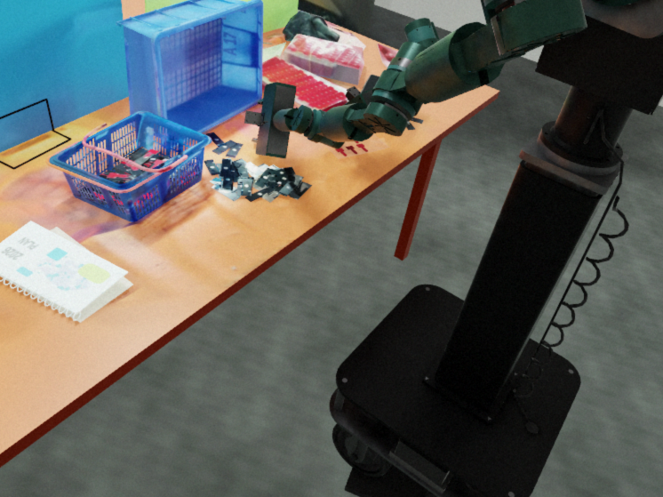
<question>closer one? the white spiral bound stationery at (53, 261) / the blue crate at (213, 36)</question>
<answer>white spiral bound stationery</answer>
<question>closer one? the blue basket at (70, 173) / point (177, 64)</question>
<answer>blue basket at (70, 173)</answer>
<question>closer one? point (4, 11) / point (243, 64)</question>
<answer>point (4, 11)</answer>
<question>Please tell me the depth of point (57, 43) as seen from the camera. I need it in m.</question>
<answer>1.187</answer>
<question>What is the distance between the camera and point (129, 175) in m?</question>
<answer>1.156</answer>
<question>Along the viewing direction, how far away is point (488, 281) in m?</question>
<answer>1.124</answer>
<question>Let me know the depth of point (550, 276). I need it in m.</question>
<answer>1.038</answer>
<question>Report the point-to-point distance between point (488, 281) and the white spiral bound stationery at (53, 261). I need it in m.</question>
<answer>0.773</answer>
